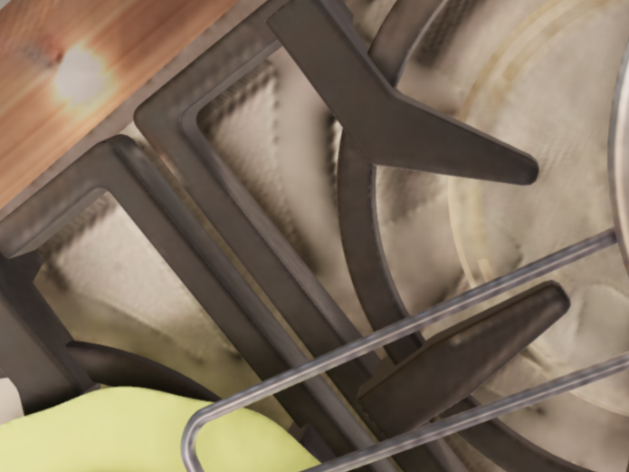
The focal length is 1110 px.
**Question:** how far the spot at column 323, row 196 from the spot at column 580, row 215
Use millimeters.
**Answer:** 46

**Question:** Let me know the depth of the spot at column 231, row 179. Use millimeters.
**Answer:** 202

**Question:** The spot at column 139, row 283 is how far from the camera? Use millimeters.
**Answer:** 212

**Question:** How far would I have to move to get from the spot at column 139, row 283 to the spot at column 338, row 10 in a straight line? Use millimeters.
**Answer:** 65

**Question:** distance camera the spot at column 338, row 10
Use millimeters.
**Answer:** 188

